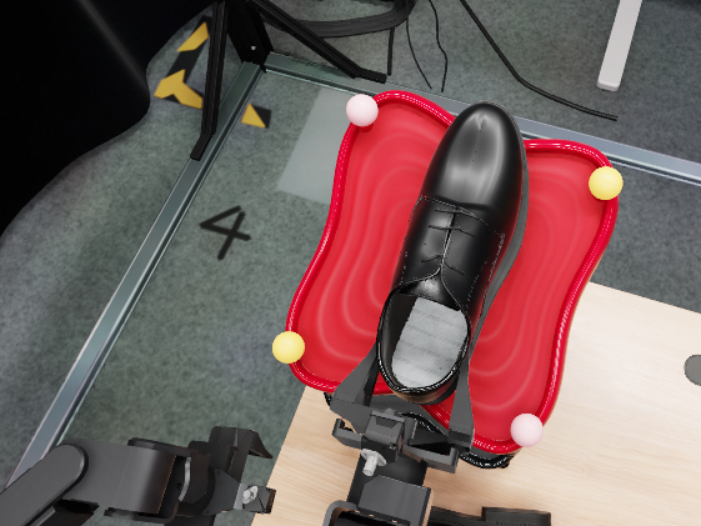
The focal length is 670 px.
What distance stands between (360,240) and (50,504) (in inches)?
15.12

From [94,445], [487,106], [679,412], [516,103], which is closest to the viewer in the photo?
[487,106]

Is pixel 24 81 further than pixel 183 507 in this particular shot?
Yes

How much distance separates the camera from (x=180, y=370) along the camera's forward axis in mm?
1783

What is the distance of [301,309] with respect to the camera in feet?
2.30

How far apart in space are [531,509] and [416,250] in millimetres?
526

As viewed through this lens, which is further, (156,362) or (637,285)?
(156,362)

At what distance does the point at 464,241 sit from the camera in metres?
0.55

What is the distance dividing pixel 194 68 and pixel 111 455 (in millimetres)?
1633

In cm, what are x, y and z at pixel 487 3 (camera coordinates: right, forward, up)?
(43.7, 205.8, 82.5)

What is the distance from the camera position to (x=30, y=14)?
1.58 meters

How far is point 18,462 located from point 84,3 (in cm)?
110.3

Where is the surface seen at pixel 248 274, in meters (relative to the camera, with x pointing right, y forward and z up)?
(-0.264, 1.849, -0.029)

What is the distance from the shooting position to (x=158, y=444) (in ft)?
2.34

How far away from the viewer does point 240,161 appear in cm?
197.7

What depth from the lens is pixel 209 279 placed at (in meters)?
1.86

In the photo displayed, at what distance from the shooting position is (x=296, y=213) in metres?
1.89
